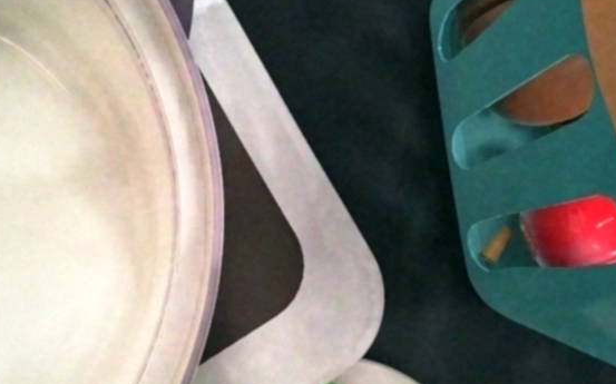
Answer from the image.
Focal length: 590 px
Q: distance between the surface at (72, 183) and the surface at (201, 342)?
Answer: About 2.5 inches.
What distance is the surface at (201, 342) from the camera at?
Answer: That's 2.9 inches.
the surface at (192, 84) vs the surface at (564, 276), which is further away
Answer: The surface at (564, 276) is deeper.
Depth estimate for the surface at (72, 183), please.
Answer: I'd estimate 4.8 inches.
